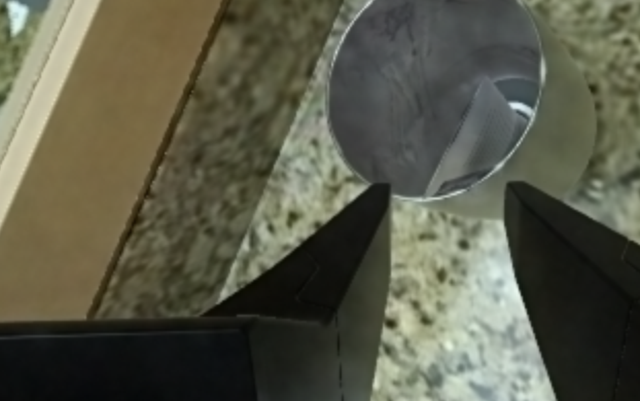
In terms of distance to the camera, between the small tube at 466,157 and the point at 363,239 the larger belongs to the small tube at 466,157.
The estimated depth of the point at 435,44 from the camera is 19.8 centimetres.
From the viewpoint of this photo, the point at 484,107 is 12.9 centimetres away.
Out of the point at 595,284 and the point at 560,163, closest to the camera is the point at 595,284.
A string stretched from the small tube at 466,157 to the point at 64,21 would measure 19.3 centimetres.
